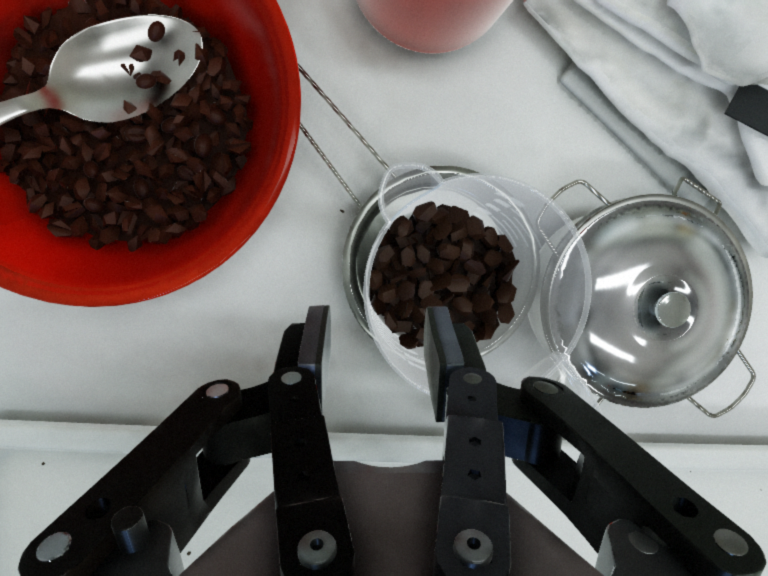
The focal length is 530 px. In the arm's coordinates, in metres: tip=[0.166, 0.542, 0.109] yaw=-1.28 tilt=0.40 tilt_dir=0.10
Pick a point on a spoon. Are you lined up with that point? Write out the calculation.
Spoon: at (87, 75)
Going straight down, the gripper lands at: (370, 316)
Error right in the image ≈ -0.121 m
Error up in the image ≈ 0.102 m
Image right, in the arm's axes = (cos(yaw), sin(yaw)) = (cos(-1.28), sin(-1.28)) = (0.287, -0.958)
Image up, in the arm's axes = (-sin(yaw), cos(yaw)) = (0.958, 0.287)
Move = error right × image right + error up × image up = -0.121 × (0.287, -0.958) + 0.102 × (0.958, 0.287) = (0.063, 0.145) m
Goal = tip + move = (0.166, 0.542) + (0.063, 0.145) = (0.229, 0.687) m
Distance to move = √(0.063² + 0.145²) = 0.158 m
Lined up (within 0.02 m)? 0.158 ≥ 0.02, so no
